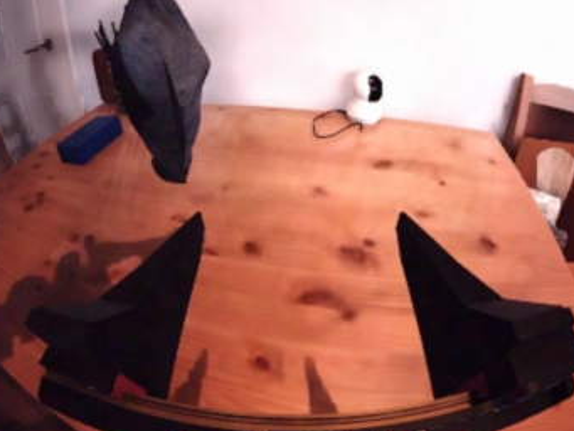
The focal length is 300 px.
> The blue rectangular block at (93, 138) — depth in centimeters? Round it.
Maybe 55 cm.
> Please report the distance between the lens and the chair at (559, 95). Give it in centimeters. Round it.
50 cm or so.
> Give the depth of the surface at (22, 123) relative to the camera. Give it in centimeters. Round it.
Approximately 101 cm.
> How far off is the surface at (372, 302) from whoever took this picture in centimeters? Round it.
Estimated at 32 cm.
